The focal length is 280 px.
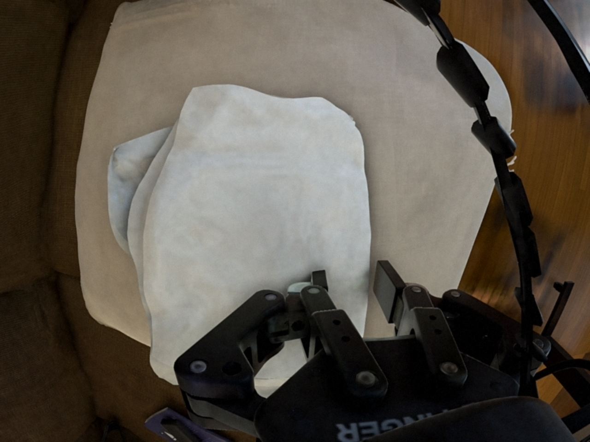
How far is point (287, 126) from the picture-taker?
0.13 metres

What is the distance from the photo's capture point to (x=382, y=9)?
18.7 centimetres

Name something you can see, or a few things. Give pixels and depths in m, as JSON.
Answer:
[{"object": "dark remote", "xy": [178, 428], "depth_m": 0.417}]

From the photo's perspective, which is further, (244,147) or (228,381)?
(244,147)

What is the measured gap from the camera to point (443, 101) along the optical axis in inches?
6.63

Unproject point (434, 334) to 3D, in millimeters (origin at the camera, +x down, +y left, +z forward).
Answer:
(38, -46, 80)

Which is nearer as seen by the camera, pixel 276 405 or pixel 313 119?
pixel 276 405

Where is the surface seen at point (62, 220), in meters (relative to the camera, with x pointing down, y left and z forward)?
(-0.001, 0.378, 0.348)

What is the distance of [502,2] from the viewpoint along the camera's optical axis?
0.60 meters

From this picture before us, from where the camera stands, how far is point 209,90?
121mm

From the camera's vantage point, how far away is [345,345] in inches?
3.09

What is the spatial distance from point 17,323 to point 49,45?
1.562ft

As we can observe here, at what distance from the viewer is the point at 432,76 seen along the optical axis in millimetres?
168

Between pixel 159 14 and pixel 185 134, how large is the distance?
0.17 m

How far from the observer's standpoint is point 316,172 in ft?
0.44

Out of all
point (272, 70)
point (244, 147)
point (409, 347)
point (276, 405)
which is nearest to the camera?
point (276, 405)

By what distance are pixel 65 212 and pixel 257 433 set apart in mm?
467

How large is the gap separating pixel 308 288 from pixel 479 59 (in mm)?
269
